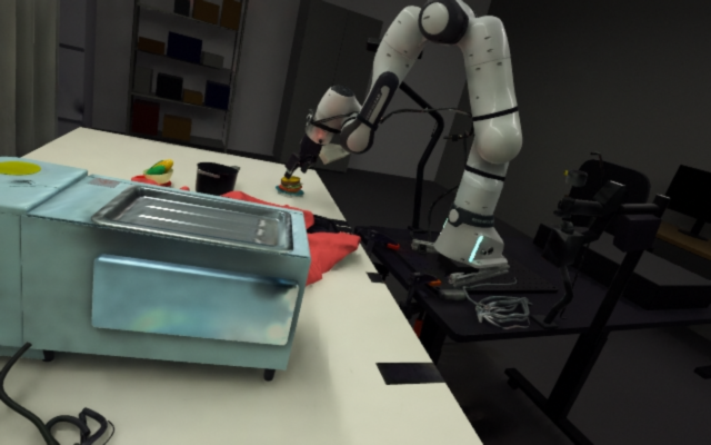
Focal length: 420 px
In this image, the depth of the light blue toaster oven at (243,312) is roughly 51.5 cm.
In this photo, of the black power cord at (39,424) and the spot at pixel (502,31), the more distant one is the spot at pixel (502,31).
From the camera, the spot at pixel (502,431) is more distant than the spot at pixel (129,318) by 126.0 cm.
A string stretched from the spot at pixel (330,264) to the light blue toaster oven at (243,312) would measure 45.3 cm.
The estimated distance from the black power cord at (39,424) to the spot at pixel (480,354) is 215.7 cm.
